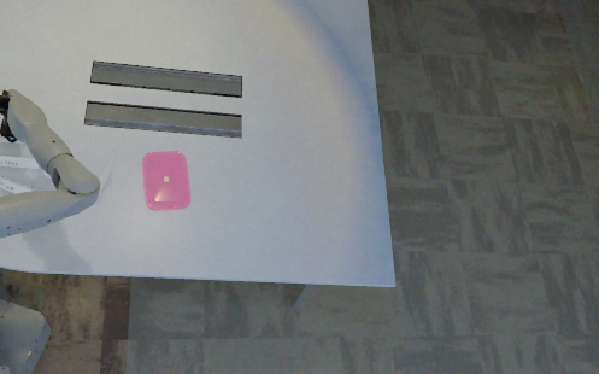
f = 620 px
Which is nearer to us in this shot, the spot at pixel <117, 305> or the spot at pixel <124, 269>? Answer in JSON.

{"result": "spot at pixel <124, 269>"}

Can you tell how far the pink container lid at <163, 180> is from the camera? Report lengths in m. Roughly is fine. Answer in JSON.

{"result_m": 2.3}

Work out which of the spot at pixel <339, 19> and the spot at pixel <207, 186> is closer to the camera. Answer in JSON.

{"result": "spot at pixel <207, 186>"}

Along the camera's depth axis, how much farther is the spot at pixel <65, 313> than the spot at pixel <130, 253>? Report lengths in m. Roughly is fine. Answer in JSON.

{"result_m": 0.9}

How far are the spot at pixel <124, 269> and the pink container lid at <163, 180> from each other? Report lengths in m. Roughly is fine. Answer in JSON.

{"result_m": 0.4}

What's the as-the-crow-flies distance from the spot at pixel <83, 130> to the spot at pixel <65, 313>? Report lengths in m. Roughly is fine. Answer in JSON.

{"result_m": 1.1}

